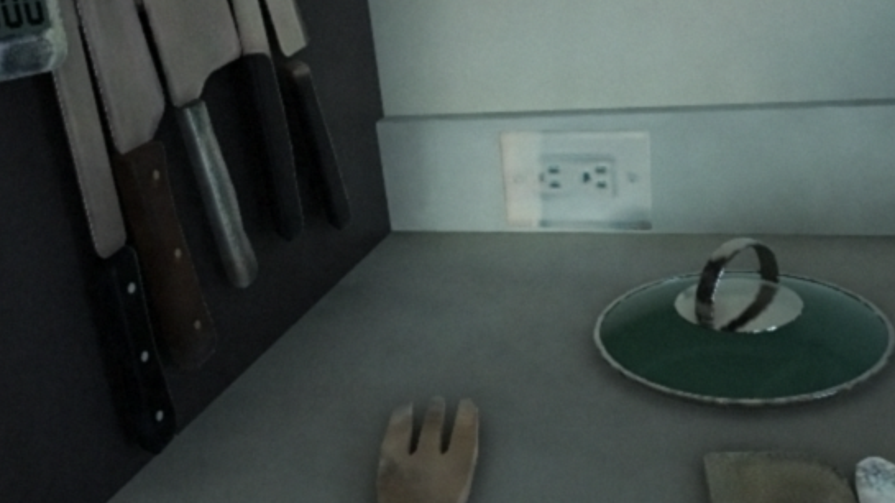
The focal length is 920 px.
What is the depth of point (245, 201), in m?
0.604
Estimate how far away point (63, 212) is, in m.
0.453
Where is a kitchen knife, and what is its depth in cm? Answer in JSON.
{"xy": [250, 36], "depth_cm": 57.7}
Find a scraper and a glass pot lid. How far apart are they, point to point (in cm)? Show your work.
Scraper: at (757, 498), depth ≈ 41.6 cm
Glass pot lid: at (688, 331), depth ≈ 54.4 cm
Difference across the image ≈ 6.1 cm
Depth difference = 54.4 - 41.6 = 12.8 cm
Total distance = sqrt(difference across the image^2 + depth difference^2) = sqrt(6.1^2 + 12.8^2) = 14.2 cm
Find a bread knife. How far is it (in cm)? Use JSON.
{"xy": [114, 263], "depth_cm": 45.3}
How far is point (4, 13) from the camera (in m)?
0.367
